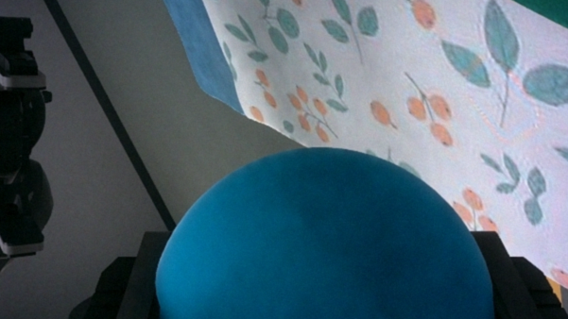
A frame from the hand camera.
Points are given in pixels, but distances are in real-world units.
(1) What's the as-the-crow-flies distance from pixel <489, 83> to pixel <292, 264>? A rough figure will do.
Solution: 37 cm
(2) distance from camera to pixel <489, 83>? A rough figure will do.
Solution: 44 cm
(3) For this image, determine the depth of pixel <387, 158>. A rough figure will do.
Solution: 61 cm
(4) Of pixel <555, 186> and pixel <235, 4>, which has the smaller depth?
Solution: pixel <555, 186>
(5) hey which is further back, pixel <292, 264> or pixel <475, 179>
Solution: pixel <475, 179>
(6) Can you tell how far pixel <412, 278> is from the camera? A rough figure will do.
Solution: 10 cm
(7) Determine the distance from pixel <555, 186> to pixel <387, 158>. A rough figure will do.
Solution: 18 cm
